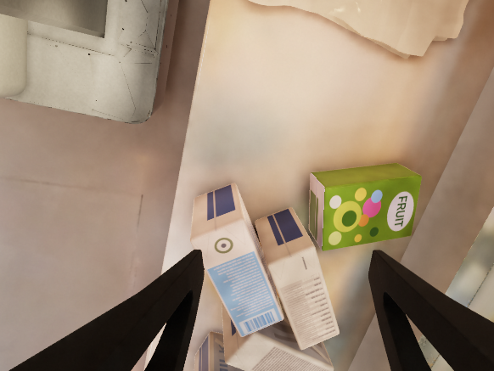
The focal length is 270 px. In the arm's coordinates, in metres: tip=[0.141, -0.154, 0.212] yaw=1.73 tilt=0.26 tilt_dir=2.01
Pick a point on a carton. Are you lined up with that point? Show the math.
Carton: pixel (225, 231)
Where the gripper would land: (243, 154)
Offset right in the picture: about -0.021 m
Offset up in the picture: about -0.032 m
Picture right, in the arm's axes = (cos(yaw), sin(yaw)) = (cos(1.73), sin(1.73)) = (-0.159, 0.987)
Picture up, in the arm's axes = (-sin(yaw), cos(yaw)) = (-0.987, -0.159)
Move = offset right * picture right + offset up * picture up = -0.021 * (-0.159, 0.987) + (-0.032) * (-0.987, -0.159) = (0.035, -0.016) m
Target = tip + move = (0.141, -0.154) + (0.035, -0.016) = (0.176, -0.170) m
Length of the move = sqrt(0.035^2 + (-0.016)^2) = 0.038 m
Lined up (within 0.02 m)? 0.038 >= 0.02, so no
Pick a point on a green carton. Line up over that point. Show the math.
Green carton: pixel (367, 193)
Where the gripper would land: (243, 154)
Offset right in the picture: about 0.101 m
Offset up in the picture: about -0.029 m
Picture right, in the arm's axes = (cos(yaw), sin(yaw)) = (cos(1.73), sin(1.73)) = (-0.159, 0.987)
Picture up, in the arm's axes = (-sin(yaw), cos(yaw)) = (-0.987, -0.159)
Move = offset right * picture right + offset up * picture up = 0.101 * (-0.159, 0.987) + (-0.029) * (-0.987, -0.159) = (0.013, 0.104) m
Target = tip + move = (0.141, -0.154) + (0.013, 0.104) = (0.154, -0.050) m
Length of the move = sqrt(0.013^2 + 0.104^2) = 0.105 m
Lined up before moving (within 0.02 m)? 0.105 >= 0.02, so no
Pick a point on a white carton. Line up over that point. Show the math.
White carton: pixel (279, 240)
Where the gripper would land: (243, 154)
Offset right in the picture: about 0.023 m
Offset up in the picture: about -0.061 m
Picture right, in the arm's axes = (cos(yaw), sin(yaw)) = (cos(1.73), sin(1.73)) = (-0.159, 0.987)
Picture up, in the arm's axes = (-sin(yaw), cos(yaw)) = (-0.987, -0.159)
Move = offset right * picture right + offset up * picture up = 0.023 * (-0.159, 0.987) + (-0.061) * (-0.987, -0.159) = (0.057, 0.032) m
Target = tip + move = (0.141, -0.154) + (0.057, 0.032) = (0.198, -0.122) m
Length of the move = sqrt(0.057^2 + 0.032^2) = 0.065 m
Lined up before moving (within 0.02 m)? 0.065 >= 0.02, so no
